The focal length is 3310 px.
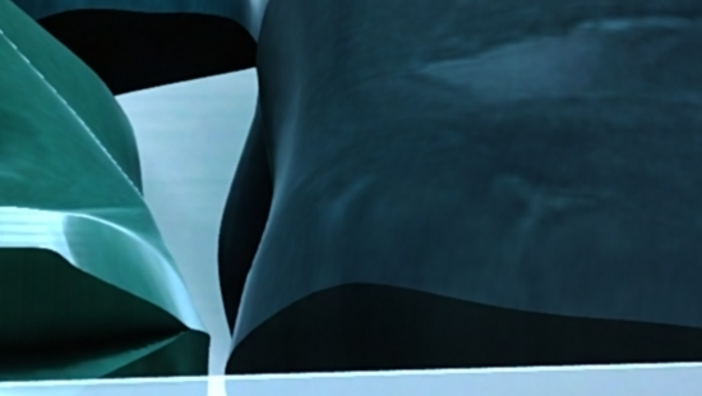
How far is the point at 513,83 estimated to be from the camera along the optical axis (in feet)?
1.208

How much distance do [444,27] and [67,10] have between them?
6.4cm

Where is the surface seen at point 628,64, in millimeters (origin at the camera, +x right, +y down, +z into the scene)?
(31, -15, 371)

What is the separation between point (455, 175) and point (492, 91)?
0.012m

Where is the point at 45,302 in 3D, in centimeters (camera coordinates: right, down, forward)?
(-3.3, 1.1, 36.1)

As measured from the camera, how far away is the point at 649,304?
0.352 m

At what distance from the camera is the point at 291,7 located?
0.397m

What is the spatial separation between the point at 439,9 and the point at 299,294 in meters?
0.042

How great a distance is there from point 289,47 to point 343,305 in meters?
0.046

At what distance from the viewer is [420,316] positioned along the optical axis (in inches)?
14.09

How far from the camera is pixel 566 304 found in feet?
1.160

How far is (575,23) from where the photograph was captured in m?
0.374

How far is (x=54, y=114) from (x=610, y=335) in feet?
0.246

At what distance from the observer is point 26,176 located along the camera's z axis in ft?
1.227

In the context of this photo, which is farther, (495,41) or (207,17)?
(207,17)

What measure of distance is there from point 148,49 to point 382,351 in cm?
8.2

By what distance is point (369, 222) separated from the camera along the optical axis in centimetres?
35.8

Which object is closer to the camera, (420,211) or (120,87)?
(420,211)

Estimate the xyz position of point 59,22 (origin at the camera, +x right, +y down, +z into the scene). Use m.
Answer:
(-0.037, -0.022, 0.422)

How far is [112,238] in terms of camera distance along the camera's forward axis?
14.42 inches
